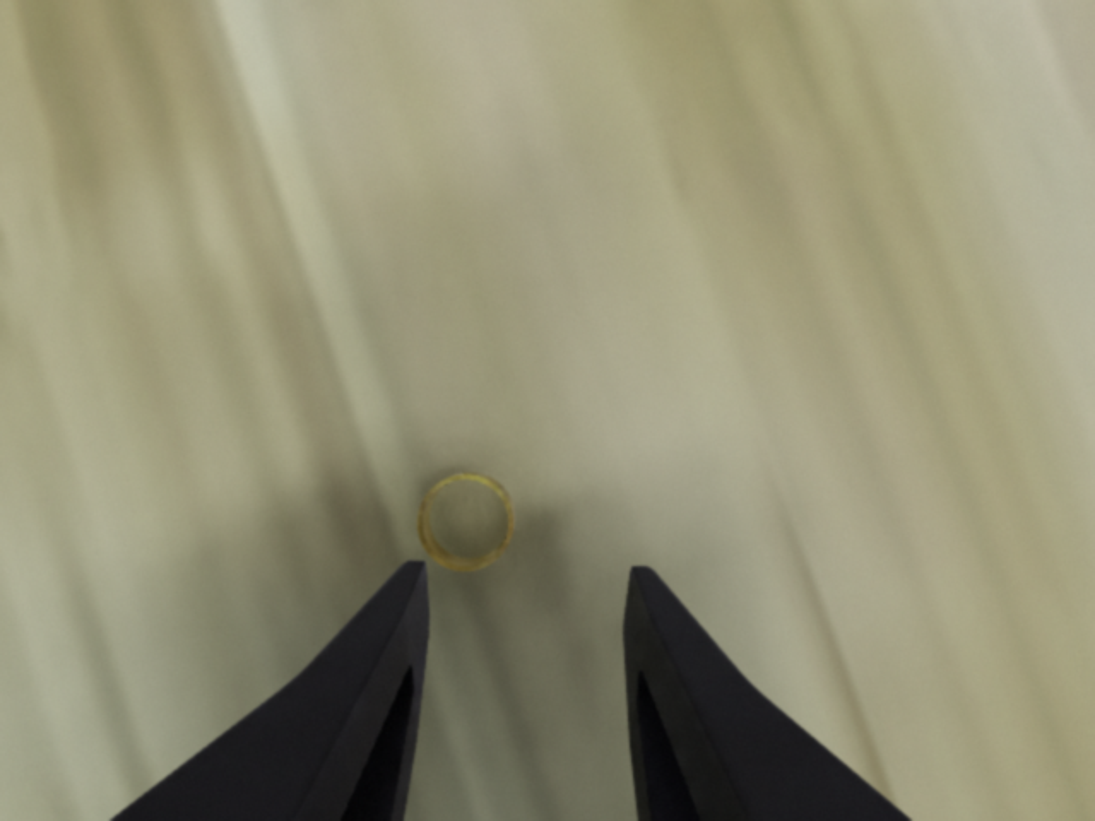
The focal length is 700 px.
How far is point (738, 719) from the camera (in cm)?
6.6
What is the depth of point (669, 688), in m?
0.078
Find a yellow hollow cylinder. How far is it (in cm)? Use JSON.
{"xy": [423, 529], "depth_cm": 14.0}
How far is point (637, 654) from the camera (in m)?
0.097
